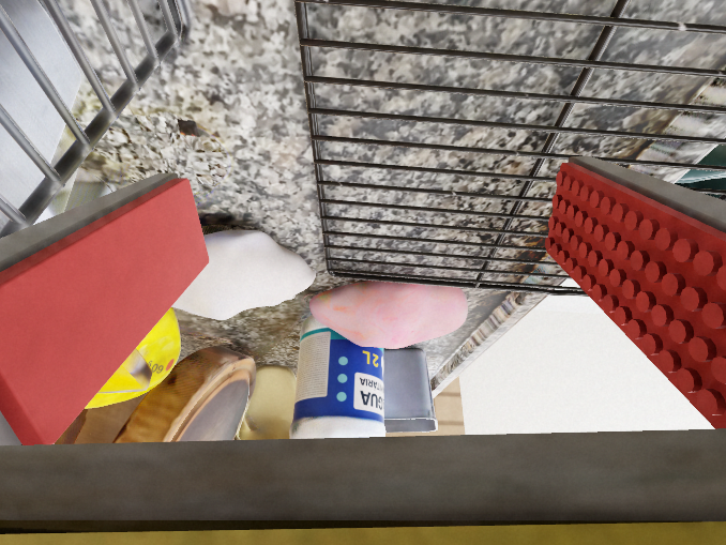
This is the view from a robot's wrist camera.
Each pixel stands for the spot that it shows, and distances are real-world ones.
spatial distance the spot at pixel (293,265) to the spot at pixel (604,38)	27.6 centimetres
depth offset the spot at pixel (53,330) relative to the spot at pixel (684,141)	-18.6 centimetres
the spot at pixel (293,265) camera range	37.0 centimetres
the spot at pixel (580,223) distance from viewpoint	7.7 centimetres
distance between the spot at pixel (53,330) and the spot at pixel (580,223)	8.8 centimetres
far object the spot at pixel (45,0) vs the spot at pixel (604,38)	The spot at pixel (604,38)
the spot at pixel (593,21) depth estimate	18.7 centimetres
